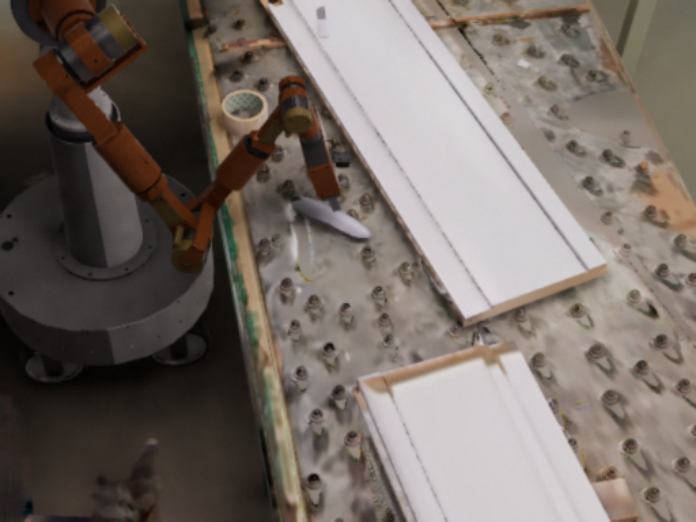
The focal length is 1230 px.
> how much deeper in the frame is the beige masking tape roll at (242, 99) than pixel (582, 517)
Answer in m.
0.61 m behind.
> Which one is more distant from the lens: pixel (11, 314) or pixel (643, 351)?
Pixel (11, 314) lies farther out.
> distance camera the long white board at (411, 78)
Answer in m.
2.56 m, roughly.
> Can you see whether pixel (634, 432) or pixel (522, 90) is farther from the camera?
Pixel (522, 90), by depth.
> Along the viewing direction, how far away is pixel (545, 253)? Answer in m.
Approximately 2.27 m.
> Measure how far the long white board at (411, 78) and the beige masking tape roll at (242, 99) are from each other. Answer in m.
Roughly 0.35 m.
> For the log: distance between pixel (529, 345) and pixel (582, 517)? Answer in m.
Roughly 0.37 m.
